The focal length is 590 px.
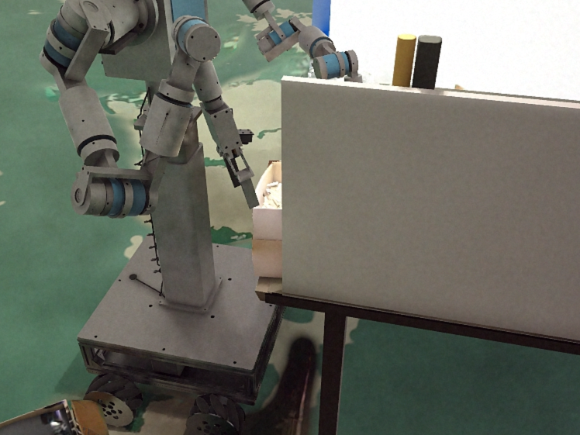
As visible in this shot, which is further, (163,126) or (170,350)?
(170,350)

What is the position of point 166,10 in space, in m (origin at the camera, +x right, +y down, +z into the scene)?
(-0.279, -0.466, 1.327)

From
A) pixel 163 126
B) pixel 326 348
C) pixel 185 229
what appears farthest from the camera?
pixel 185 229

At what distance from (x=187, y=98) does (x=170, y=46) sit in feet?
1.38

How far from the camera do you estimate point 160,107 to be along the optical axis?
1007mm

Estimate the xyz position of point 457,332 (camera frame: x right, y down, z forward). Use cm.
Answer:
(37.3, 25.5, 130.8)

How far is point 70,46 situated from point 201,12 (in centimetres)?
50.7

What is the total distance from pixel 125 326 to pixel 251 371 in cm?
45.4

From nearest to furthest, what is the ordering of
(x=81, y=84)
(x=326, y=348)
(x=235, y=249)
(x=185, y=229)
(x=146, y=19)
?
(x=81, y=84)
(x=146, y=19)
(x=326, y=348)
(x=185, y=229)
(x=235, y=249)

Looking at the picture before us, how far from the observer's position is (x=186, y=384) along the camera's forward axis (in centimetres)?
188.9

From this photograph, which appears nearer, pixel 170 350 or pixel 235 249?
pixel 170 350

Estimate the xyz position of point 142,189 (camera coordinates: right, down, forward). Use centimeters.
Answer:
(-26.4, -5.0, 105.5)

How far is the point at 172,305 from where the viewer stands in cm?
196.9

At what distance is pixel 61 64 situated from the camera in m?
1.14

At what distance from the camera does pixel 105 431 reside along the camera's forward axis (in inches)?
71.56

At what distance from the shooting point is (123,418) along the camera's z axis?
6.299 feet

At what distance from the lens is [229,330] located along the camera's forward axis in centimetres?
189.6

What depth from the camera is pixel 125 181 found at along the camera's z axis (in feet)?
3.39

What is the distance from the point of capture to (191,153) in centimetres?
168.1

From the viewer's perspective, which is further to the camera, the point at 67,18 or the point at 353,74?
the point at 353,74

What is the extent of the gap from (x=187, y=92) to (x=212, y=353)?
40.59 inches

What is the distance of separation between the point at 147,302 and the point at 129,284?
0.12m

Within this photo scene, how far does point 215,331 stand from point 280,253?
0.65m
